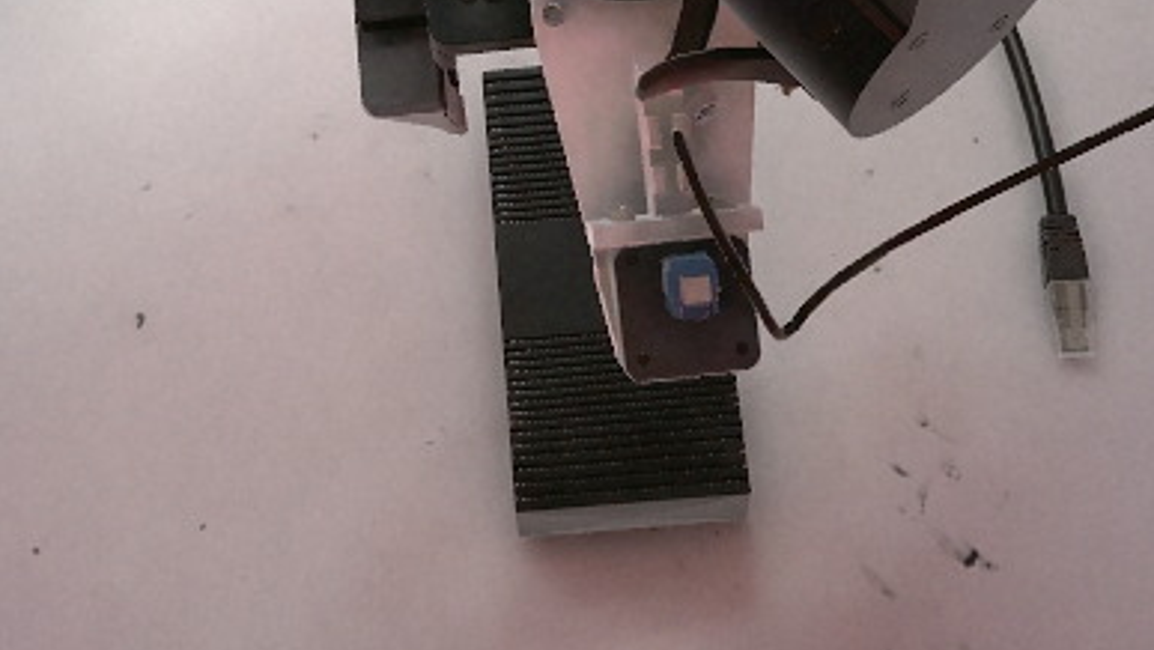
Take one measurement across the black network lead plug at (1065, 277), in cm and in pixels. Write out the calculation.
True span ~ 4.4 cm
Opposite edges: (1058, 215), (1074, 357)
Span in pixels = sqrt((1074 - 1058)**2 + (357 - 215)**2) = 143 px
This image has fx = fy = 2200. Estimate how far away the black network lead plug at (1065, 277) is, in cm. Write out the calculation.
Depth = focal length * true span / span in pixels = 2200 * 4.4 / 143 = 67.7 cm
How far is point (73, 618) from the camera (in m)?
0.64
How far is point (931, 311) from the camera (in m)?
0.66
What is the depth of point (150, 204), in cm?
69.5
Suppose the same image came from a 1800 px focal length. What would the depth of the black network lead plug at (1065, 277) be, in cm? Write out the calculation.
Depth = focal length * true span / span in pixels = 1800 * 4.4 / 143 = 55.4 cm
